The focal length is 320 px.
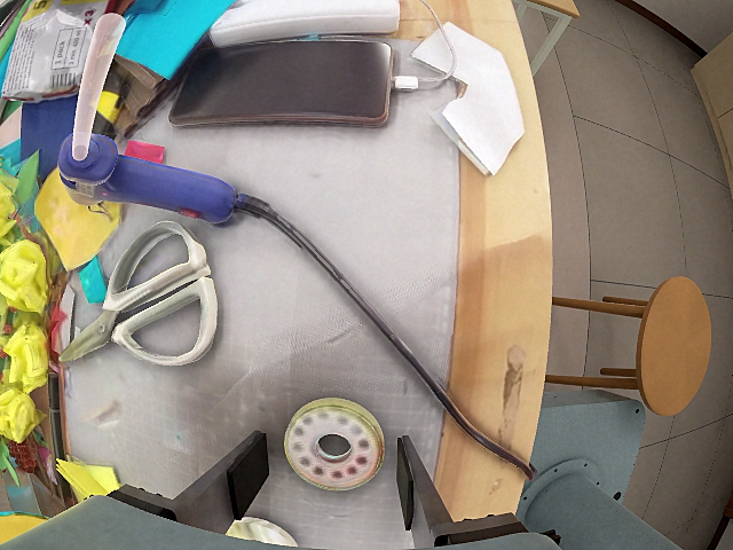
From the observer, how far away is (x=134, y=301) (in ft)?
0.55

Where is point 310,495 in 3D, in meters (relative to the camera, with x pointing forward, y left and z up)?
(0.166, 0.035, -0.138)

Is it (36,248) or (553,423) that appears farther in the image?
(553,423)

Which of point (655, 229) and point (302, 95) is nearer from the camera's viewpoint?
point (302, 95)

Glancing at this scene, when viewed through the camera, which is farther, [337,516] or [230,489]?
[337,516]

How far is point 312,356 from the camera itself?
0.18m

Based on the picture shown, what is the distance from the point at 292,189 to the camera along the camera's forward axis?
0.19 metres

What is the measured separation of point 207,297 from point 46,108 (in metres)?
0.27

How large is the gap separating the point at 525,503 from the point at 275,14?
0.85 meters

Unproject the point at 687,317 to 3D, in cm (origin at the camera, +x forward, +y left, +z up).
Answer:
(46.1, -72.6, -9.7)

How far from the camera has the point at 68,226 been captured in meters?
0.18

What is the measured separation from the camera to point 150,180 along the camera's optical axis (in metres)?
0.14

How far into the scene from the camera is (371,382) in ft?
0.57

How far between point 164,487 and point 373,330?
19.6 centimetres

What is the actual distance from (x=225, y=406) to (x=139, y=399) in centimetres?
7.1

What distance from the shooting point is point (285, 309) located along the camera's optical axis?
0.18 m

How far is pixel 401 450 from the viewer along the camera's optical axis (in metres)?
0.14
